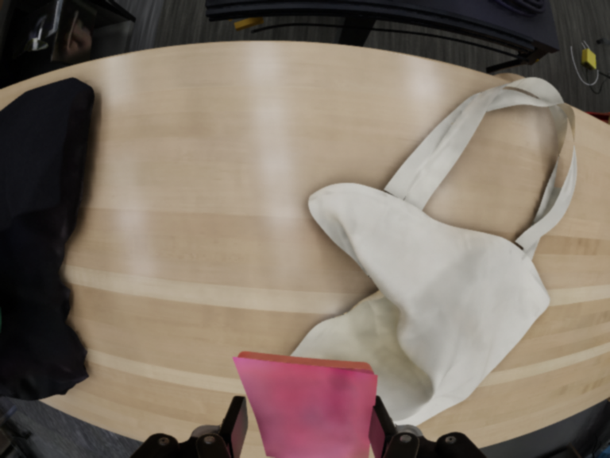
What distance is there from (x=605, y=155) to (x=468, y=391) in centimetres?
41.3

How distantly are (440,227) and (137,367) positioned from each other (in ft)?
1.403

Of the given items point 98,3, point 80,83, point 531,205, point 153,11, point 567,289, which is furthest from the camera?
point 153,11

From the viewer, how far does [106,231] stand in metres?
0.305

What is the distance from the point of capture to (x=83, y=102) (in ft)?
0.830

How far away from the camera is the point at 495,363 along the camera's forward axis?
33.7 cm

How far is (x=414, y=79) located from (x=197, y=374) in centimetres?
43.6

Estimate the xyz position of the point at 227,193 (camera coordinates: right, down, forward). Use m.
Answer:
(-0.079, -0.036, 0.297)

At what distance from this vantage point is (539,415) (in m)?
0.382

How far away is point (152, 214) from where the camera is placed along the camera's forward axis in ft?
0.987

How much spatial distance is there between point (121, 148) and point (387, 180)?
11.57 inches

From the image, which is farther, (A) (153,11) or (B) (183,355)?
(A) (153,11)

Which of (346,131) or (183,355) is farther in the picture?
(183,355)

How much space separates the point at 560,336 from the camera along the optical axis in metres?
0.343

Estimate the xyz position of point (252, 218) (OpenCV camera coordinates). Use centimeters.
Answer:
(-5.3, -1.1, 30.2)

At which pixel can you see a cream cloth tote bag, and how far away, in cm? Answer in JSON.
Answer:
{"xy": [495, 293], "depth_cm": 28.2}

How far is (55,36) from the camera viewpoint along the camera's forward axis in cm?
62.7

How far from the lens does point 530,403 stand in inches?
14.63
